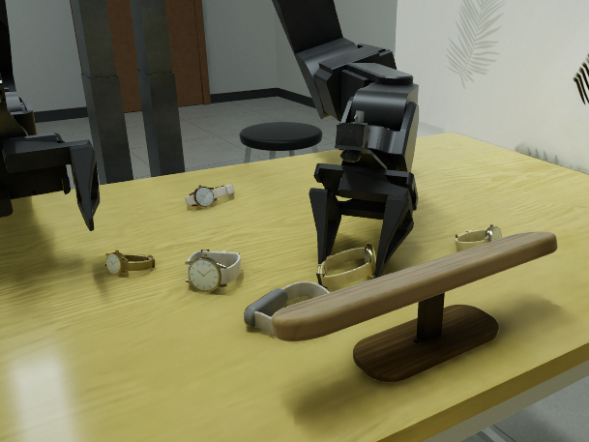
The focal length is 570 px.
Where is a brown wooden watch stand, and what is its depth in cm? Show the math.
Pixel: (428, 289)
Edge pixels: (409, 266), (439, 363)
Size in pixels = √((439 − 409)² + (363 − 266)²) = 102 px
Actual size ≈ 7.7 cm
Depth = focal length × actual size ÷ size in pixels = 570 × 7.7 ÷ 102 = 43.0 cm
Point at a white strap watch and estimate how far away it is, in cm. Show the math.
Pixel: (201, 273)
Edge pixels: (186, 270), (240, 270)
Size in pixels = 240 − 186 = 54 px
Actual size ≈ 5.0 cm
Depth = focal length × actual size ÷ size in pixels = 570 × 5.0 ÷ 54 = 52.8 cm
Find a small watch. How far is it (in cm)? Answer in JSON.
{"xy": [132, 261], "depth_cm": 55.7}
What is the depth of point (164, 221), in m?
0.685
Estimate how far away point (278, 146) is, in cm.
211.9
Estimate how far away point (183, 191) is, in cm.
78.3
